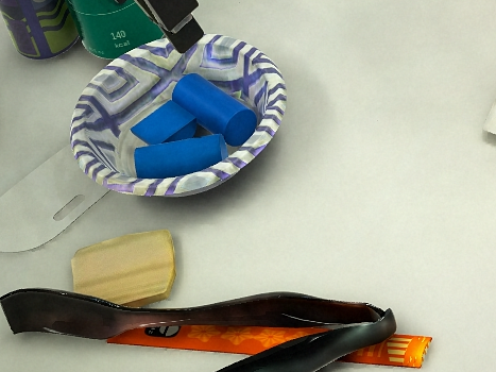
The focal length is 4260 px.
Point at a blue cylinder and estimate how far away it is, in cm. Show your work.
Location: (203, 95)
Edges: (202, 126), (225, 92)
Size in pixels = sqrt((225 - 202)^2 + (126 - 92)^2) = 41 px
Actual size ≈ 2.8 cm
Distance = focal length * actual size / size in pixels = 4260 * 2.8 / 41 = 290.9 cm
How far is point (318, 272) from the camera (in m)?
2.80
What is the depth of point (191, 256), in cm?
284.1
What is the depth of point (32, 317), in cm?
282.2
